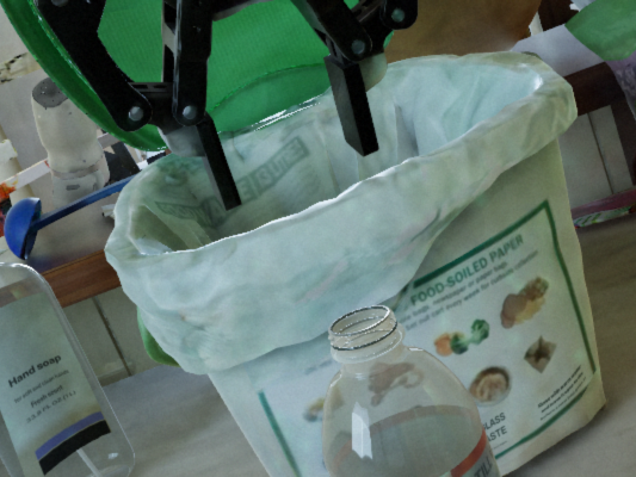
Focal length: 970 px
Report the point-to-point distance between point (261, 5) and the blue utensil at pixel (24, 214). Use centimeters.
~34.1 centimetres.
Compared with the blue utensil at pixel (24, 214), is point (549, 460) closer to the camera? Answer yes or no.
Yes.
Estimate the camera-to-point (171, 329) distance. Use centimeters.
~51.9 centimetres.
